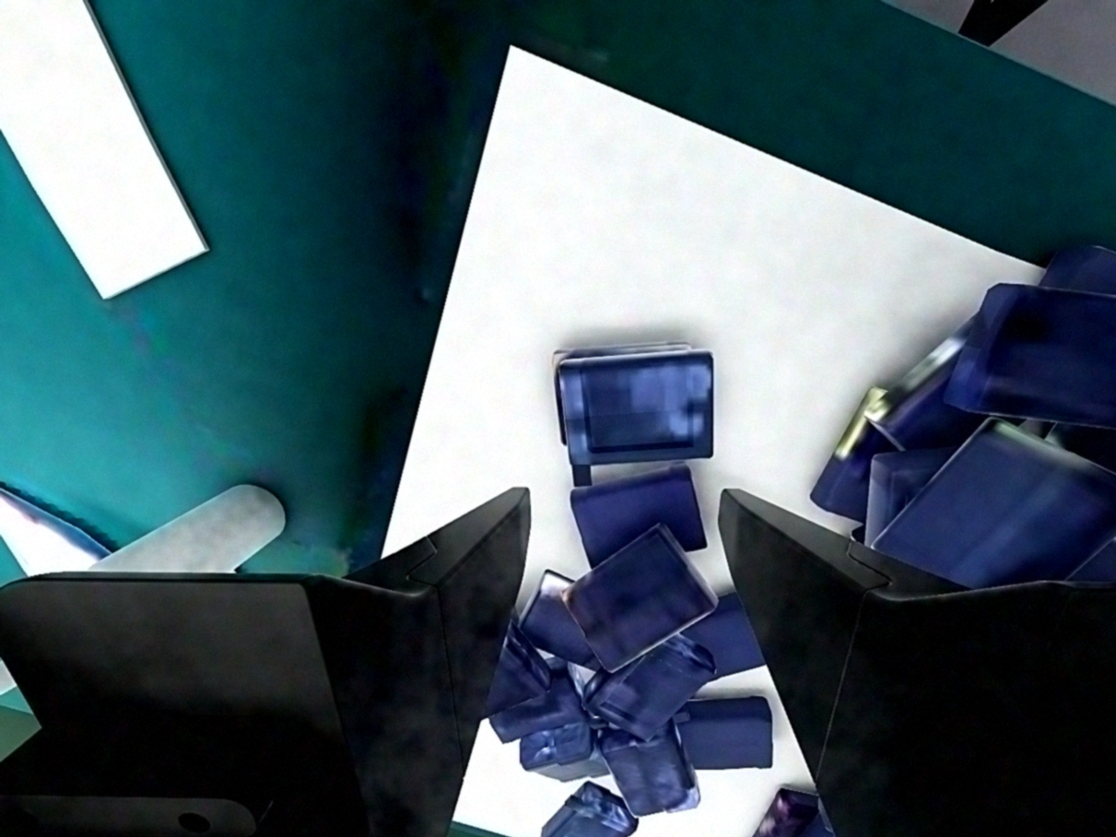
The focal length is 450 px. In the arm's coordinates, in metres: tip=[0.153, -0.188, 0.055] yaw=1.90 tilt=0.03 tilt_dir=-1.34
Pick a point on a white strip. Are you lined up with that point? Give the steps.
White strip: pixel (77, 166)
Going straight down, the gripper lands at: (622, 456)
Gap right in the image ≈ -0.182 m
Gap up in the image ≈ 0.088 m
Image right, in the arm's axes = (cos(yaw), sin(yaw)) = (cos(1.90), sin(1.90)) = (-0.323, 0.946)
Image up, in the arm's axes = (-sin(yaw), cos(yaw)) = (-0.946, -0.323)
Move = gap right · image right + gap up · image up = -0.182 · (-0.323, 0.946) + 0.088 · (-0.946, -0.323) = (-0.024, -0.201) m
New position = tip + move = (0.153, -0.188) + (-0.024, -0.201) = (0.129, -0.389) m
Length of the move = √((-0.024)² + (-0.201)²) = 0.202 m
Lined up (within 0.02 m)? 0.202 ≥ 0.02, so no
